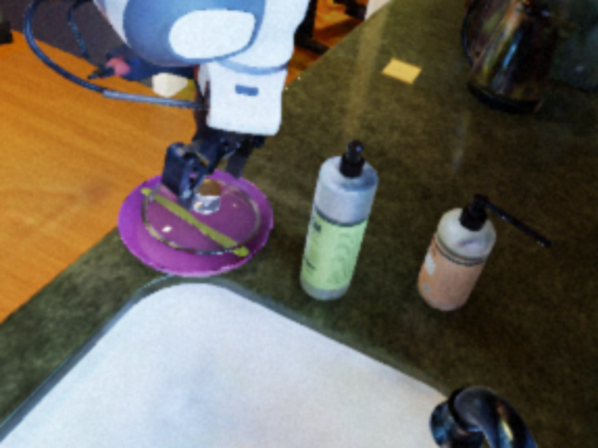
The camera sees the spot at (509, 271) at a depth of 0.698 m.
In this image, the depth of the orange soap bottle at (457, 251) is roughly 0.563 m.
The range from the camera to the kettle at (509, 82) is 0.964 m.
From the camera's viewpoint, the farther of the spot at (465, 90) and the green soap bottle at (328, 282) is the spot at (465, 90).
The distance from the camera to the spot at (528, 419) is 0.551 m.
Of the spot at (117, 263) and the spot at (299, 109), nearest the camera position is the spot at (117, 263).
